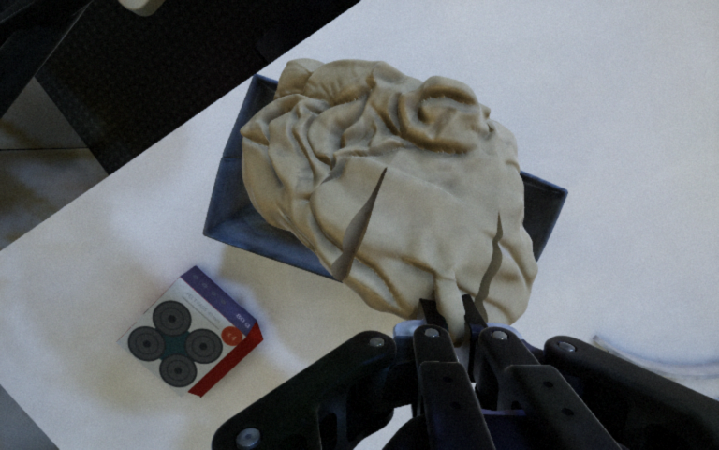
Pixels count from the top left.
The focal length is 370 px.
Work out how far the beige cloth at (x=388, y=232) is from the camera's viewpoint. Tell me briefly.
6.1 inches from the camera.
Who's closer to the camera, pixel (x=580, y=14) or pixel (x=525, y=449)? Answer in a sentence.
I'd say pixel (x=525, y=449).
Let me know the depth of pixel (x=400, y=52). Tell me briefly.
16.1 inches, roughly.
What's the depth to pixel (x=103, y=80)? Tell me briefly.
46.9 inches or so.
Pixel (x=209, y=69) and pixel (x=461, y=173): which of them is farther from the lens? Tell me briefly.
Looks like pixel (x=209, y=69).
Range to pixel (x=522, y=290)? Tell me briefly.
Approximately 7.2 inches.
Kindly provide the distance between the beige cloth at (x=388, y=232) and pixel (x=103, y=80). Tell me briefly.
Best guess: 55.8 inches.
